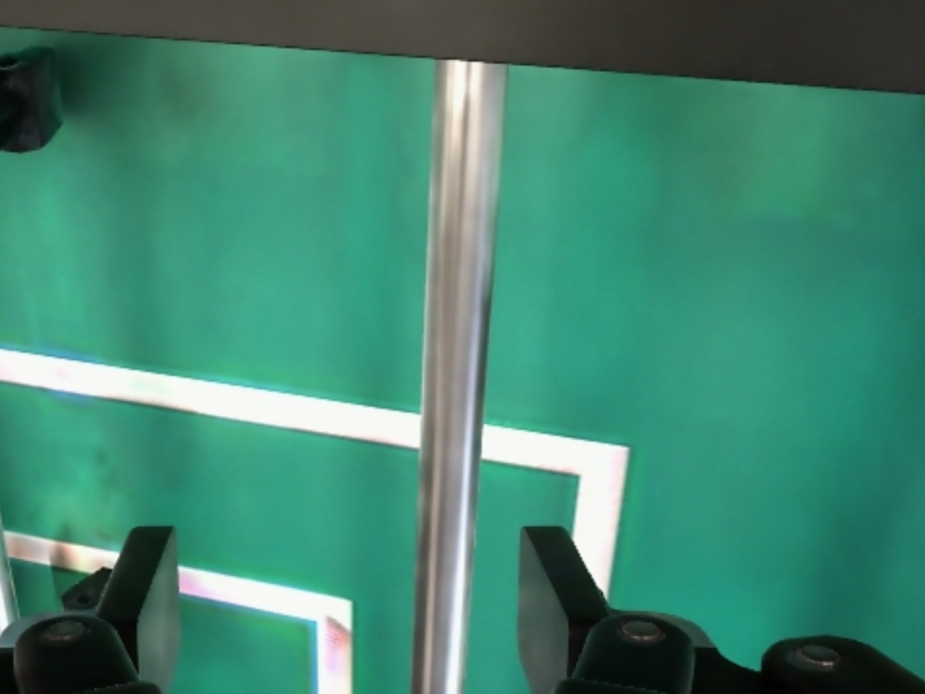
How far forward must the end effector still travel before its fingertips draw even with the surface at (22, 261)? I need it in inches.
8.7 in
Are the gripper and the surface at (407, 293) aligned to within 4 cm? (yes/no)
yes
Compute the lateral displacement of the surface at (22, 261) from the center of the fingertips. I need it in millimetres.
left 110 mm
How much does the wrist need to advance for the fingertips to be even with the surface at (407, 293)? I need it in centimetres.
18.1 cm
